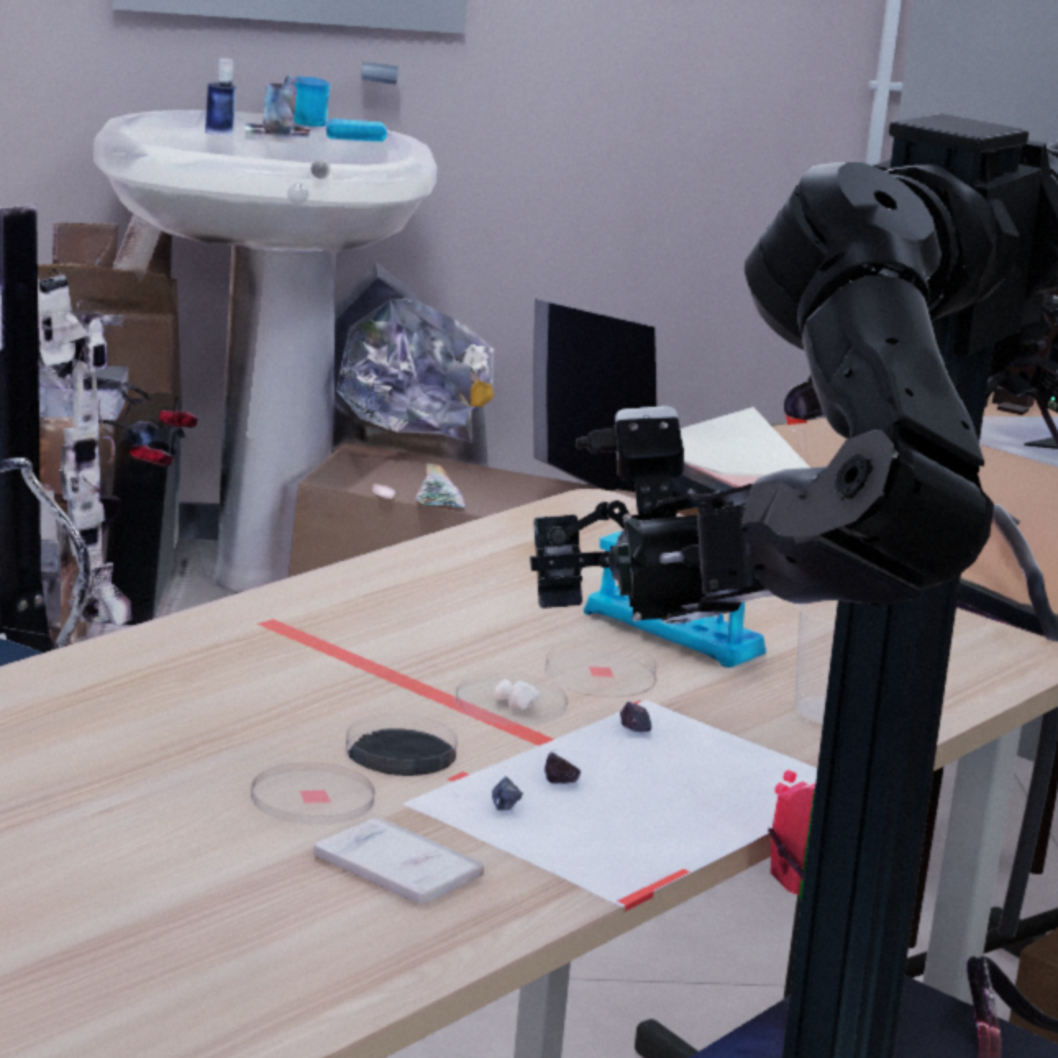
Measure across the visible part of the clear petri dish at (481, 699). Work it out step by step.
True size ≈ 9.7 cm
Edge pixels: (453, 698), (567, 698)
Size in pixels = 567 − 453 = 114 px
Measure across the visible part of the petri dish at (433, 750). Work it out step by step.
True size ≈ 9.2 cm
Edge pixels: (344, 745), (457, 745)
Size in pixels = 457 − 344 = 113 px
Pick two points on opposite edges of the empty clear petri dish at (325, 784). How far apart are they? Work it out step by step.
True size ≈ 9.6 cm
Edge pixels: (247, 793), (375, 793)
Size in pixels = 375 − 247 = 128 px
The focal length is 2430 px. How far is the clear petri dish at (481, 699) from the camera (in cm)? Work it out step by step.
Depth = focal length × true size / size in pixels = 2430 × 9.7 / 114 = 206.8 cm
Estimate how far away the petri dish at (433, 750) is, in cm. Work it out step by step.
Depth = focal length × true size / size in pixels = 2430 × 9.2 / 113 = 197.8 cm
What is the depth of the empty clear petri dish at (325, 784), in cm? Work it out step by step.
Depth = focal length × true size / size in pixels = 2430 × 9.6 / 128 = 182.2 cm
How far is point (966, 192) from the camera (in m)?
1.513
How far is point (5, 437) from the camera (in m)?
3.517
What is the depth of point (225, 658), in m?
2.043
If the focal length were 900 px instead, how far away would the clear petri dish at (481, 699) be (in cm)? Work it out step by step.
Depth = focal length × true size / size in pixels = 900 × 9.7 / 114 = 76.6 cm
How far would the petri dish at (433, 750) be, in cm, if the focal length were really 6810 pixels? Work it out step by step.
Depth = focal length × true size / size in pixels = 6810 × 9.2 / 113 = 554.4 cm
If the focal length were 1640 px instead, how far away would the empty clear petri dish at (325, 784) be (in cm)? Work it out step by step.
Depth = focal length × true size / size in pixels = 1640 × 9.6 / 128 = 123.0 cm
